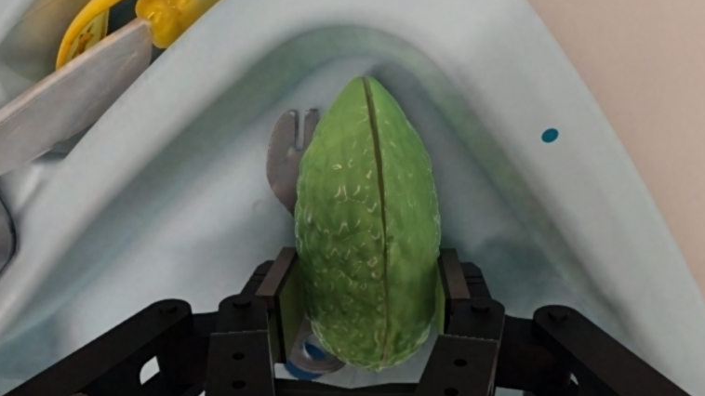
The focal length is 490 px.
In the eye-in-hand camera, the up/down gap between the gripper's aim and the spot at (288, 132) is 0.046 metres up.
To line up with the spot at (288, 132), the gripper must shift left.
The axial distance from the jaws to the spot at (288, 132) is 0.018 metres.
